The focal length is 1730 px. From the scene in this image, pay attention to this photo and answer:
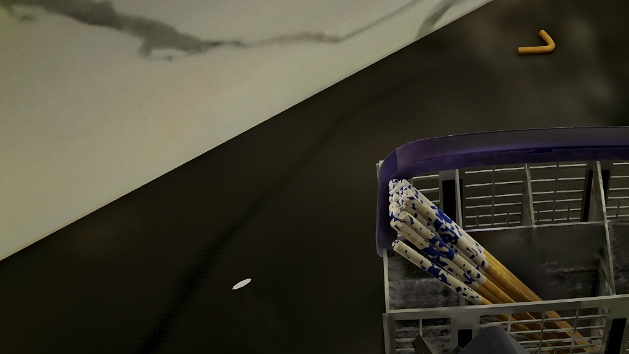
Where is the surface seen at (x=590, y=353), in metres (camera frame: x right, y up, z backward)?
(0.192, -0.122, -1.202)

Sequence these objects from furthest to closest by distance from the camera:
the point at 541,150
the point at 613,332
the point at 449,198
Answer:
the point at 449,198
the point at 613,332
the point at 541,150

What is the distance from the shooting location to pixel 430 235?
44.17 inches

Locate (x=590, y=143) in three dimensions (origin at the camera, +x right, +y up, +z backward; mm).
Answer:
(178, 22, -1116)

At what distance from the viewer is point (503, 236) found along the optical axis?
1199 mm

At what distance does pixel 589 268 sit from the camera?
4.042ft

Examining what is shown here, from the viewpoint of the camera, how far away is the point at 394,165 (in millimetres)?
1132

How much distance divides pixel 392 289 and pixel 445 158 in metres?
0.15

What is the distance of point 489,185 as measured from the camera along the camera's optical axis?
4.143 ft

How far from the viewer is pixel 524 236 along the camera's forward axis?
1.20m

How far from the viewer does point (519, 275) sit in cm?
123.4

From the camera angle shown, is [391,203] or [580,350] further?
[580,350]

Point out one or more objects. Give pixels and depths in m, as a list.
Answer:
- bent orange tube [531,51]: 1.475 m

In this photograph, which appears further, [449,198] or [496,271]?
[449,198]

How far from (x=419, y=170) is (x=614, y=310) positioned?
16.6 centimetres

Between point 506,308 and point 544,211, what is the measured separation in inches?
6.21

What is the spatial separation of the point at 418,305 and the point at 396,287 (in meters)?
0.03

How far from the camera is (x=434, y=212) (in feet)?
3.73
